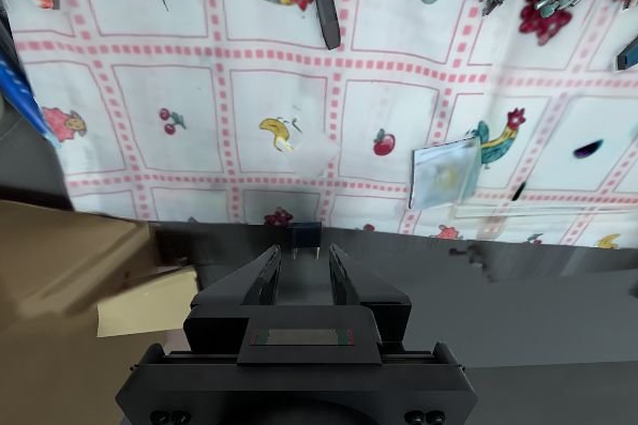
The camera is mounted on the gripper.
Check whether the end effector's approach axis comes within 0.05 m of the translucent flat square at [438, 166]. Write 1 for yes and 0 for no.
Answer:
0
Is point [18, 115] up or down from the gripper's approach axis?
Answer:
up
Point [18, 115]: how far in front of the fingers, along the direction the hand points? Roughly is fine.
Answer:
approximately 1 in
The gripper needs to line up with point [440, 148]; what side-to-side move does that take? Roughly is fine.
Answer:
right: 4 in
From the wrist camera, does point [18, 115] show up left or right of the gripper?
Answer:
left
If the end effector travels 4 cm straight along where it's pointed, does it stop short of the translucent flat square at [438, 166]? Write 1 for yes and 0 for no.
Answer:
0
